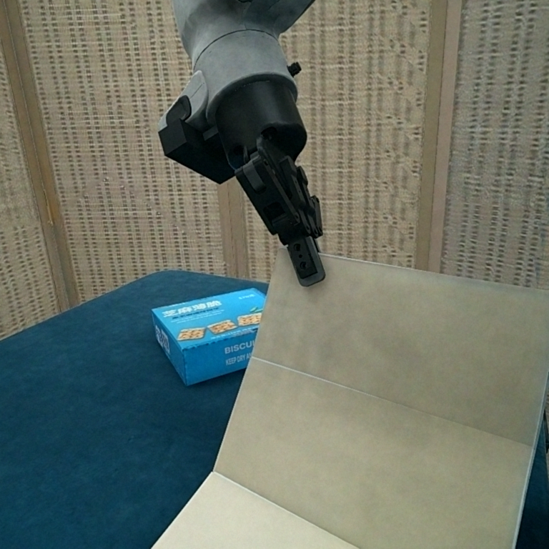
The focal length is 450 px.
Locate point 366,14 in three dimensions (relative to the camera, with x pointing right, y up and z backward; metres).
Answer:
(0.199, 0.564, -0.968)

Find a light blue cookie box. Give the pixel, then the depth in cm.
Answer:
(205, 324), 57.8 cm

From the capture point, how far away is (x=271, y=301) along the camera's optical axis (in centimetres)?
37.9

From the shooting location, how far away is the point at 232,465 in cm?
35.5

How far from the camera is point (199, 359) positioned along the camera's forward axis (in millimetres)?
531

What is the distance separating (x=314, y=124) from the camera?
3.476ft

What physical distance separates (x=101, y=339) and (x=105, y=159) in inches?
25.23

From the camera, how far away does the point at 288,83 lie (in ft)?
1.292

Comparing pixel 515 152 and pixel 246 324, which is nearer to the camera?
pixel 246 324

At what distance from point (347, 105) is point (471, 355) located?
33.89 inches

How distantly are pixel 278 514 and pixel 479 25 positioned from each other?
3.287 feet

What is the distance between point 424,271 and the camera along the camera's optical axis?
32.5 centimetres

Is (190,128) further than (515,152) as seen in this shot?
No

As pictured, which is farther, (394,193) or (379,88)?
(394,193)

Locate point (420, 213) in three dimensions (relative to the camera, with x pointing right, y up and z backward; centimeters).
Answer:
(35.6, 14.9, -108.7)

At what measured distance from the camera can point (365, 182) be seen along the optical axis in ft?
3.563

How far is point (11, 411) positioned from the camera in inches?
19.44

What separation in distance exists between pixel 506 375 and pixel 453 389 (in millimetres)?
34
